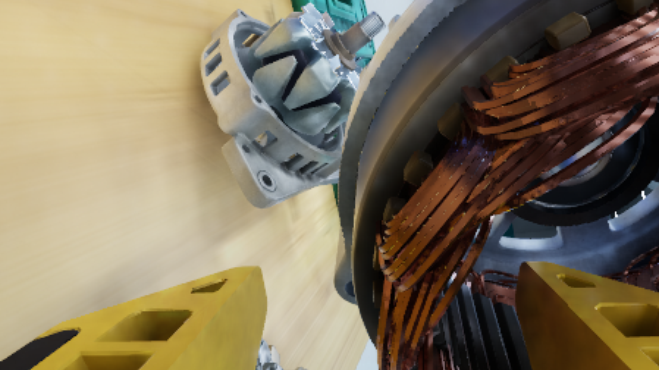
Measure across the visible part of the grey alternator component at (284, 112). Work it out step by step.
Physical span ≈ 14.6 cm
Edges: (250, 16), (312, 187)
Span in pixels = √((312 - 250)² + (187 - 16)²) = 182 px
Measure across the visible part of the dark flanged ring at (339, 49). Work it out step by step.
Physical span ≈ 3.9 cm
Edges: (327, 29), (353, 70)
Span in pixels = √((353 - 327)² + (70 - 29)²) = 49 px
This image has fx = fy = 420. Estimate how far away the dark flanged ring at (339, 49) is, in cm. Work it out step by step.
Distance = focal length × physical span / span in pixels = 420 × 3.9 / 49 = 33.4 cm
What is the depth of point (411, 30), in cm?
8.2
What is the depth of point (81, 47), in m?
0.228
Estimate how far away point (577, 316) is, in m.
0.068
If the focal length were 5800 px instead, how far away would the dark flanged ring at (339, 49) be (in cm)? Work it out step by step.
Distance = focal length × physical span / span in pixels = 5800 × 3.9 / 49 = 461.6 cm
